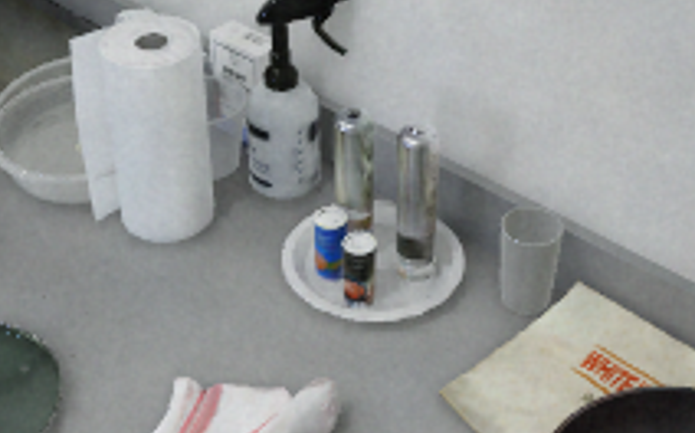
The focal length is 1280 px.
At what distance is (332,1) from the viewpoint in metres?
1.61

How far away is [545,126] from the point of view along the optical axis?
1.53 metres

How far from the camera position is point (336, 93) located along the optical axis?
5.785 feet

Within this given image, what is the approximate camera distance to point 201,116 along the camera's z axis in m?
1.61

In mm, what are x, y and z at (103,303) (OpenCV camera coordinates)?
(-307, 109, 1601)

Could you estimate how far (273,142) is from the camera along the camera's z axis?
1698mm

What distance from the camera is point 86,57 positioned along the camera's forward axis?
159.3cm

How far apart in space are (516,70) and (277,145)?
1.168 feet

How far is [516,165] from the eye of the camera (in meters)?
1.59

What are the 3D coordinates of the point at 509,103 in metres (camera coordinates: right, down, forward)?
(0.194, -0.137, 1.547)

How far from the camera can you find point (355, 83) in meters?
1.72

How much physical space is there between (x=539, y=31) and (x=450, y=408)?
0.44 metres

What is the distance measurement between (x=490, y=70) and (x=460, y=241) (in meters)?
0.26
